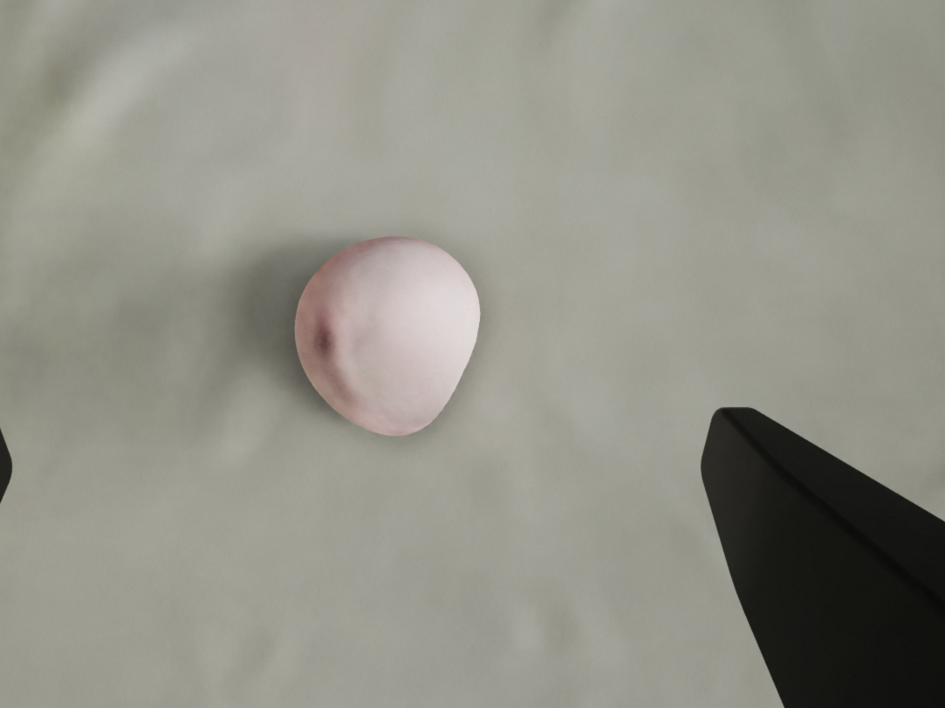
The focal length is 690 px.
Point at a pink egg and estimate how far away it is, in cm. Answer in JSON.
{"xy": [409, 296], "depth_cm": 22.2}
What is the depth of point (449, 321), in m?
0.23
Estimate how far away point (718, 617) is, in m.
0.25
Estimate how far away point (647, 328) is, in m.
0.27
